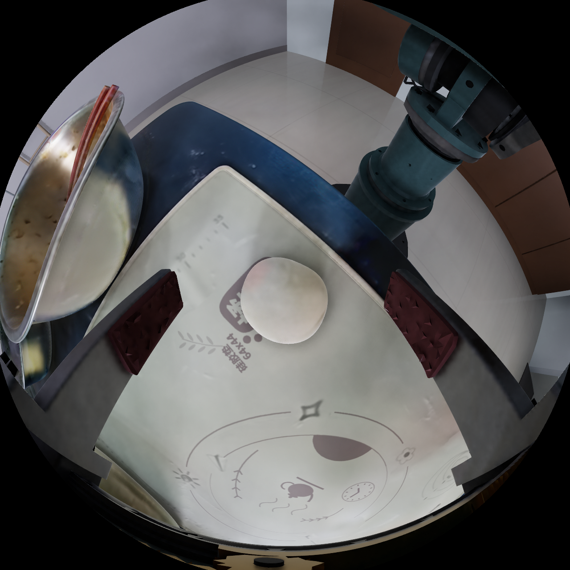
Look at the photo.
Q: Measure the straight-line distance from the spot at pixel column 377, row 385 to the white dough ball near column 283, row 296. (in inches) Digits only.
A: 4.7
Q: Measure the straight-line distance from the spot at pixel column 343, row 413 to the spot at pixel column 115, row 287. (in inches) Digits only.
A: 10.2
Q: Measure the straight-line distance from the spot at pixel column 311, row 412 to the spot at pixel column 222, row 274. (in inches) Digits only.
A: 5.6
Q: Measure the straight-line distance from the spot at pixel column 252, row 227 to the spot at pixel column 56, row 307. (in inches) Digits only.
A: 7.5
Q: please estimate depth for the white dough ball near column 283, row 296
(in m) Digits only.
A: 0.129
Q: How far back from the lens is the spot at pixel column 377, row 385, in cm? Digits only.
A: 15.4
